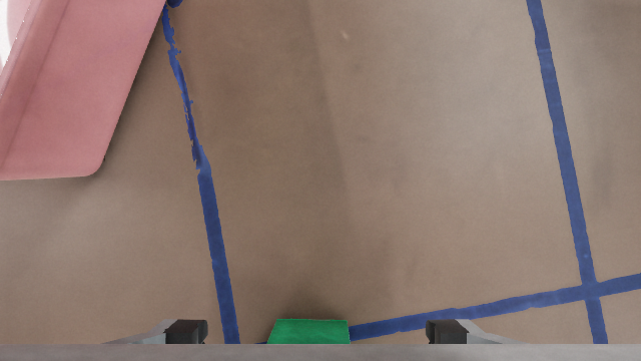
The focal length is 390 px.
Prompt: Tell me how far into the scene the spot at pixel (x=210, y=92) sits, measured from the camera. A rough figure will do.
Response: 10 in

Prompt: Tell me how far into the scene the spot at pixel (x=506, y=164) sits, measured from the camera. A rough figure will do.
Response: 10 in

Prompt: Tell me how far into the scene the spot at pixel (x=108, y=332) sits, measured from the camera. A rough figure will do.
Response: 10 in

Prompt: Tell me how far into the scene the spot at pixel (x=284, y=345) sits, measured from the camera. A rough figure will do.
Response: 3 in

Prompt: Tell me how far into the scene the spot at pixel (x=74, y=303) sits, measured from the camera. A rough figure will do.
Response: 10 in

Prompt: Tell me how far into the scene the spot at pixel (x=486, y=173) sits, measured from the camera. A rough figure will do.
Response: 10 in

